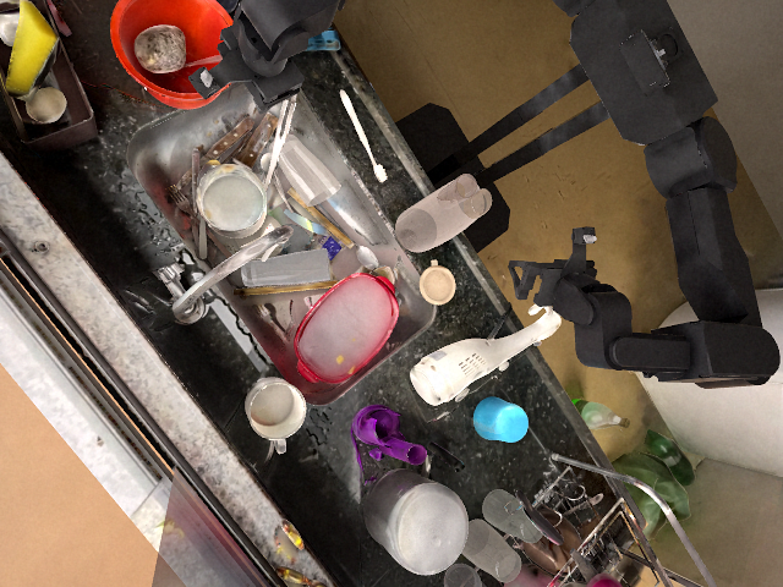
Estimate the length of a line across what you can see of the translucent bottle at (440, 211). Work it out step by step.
True size ≈ 8.4 cm
Endpoints: (429, 194), (456, 235)
Size in the image = sqrt((456 - 429)^2 + (235 - 194)^2) = 49 px
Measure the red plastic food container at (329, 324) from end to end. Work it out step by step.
True size ≈ 24.6 cm
Endpoints: (301, 374), (391, 283)
Size in the image = sqrt((391 - 301)^2 + (374 - 283)^2) = 128 px
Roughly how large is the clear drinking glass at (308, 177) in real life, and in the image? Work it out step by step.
True size ≈ 13.5 cm
Endpoints: (283, 146), (327, 199)
Size in the image = sqrt((327 - 283)^2 + (199 - 146)^2) = 69 px
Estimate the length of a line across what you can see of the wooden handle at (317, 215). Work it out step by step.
True size ≈ 17.1 cm
Endpoints: (288, 190), (352, 246)
Size in the image = sqrt((352 - 288)^2 + (246 - 190)^2) = 85 px
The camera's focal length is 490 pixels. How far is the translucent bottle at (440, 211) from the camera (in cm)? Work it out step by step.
Depth = focal length * true size / size in the image = 490 * 8.4 / 49 = 84.0 cm
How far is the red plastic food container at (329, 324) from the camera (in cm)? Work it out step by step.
Depth = focal length * true size / size in the image = 490 * 24.6 / 128 = 94.2 cm
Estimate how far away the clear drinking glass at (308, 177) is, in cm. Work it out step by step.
Depth = focal length * true size / size in the image = 490 * 13.5 / 69 = 95.9 cm
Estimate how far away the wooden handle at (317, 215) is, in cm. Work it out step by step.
Depth = focal length * true size / size in the image = 490 * 17.1 / 85 = 98.6 cm
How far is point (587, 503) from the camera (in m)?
1.04
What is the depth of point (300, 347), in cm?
90.3
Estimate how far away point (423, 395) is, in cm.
90.1
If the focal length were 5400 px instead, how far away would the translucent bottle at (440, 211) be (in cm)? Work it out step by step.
Depth = focal length * true size / size in the image = 5400 * 8.4 / 49 = 925.7 cm
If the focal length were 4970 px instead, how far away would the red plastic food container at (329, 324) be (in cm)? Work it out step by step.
Depth = focal length * true size / size in the image = 4970 * 24.6 / 128 = 955.2 cm
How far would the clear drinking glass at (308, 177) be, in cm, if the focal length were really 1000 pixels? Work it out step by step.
Depth = focal length * true size / size in the image = 1000 * 13.5 / 69 = 195.7 cm
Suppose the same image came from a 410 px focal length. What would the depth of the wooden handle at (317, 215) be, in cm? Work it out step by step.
Depth = focal length * true size / size in the image = 410 * 17.1 / 85 = 82.5 cm
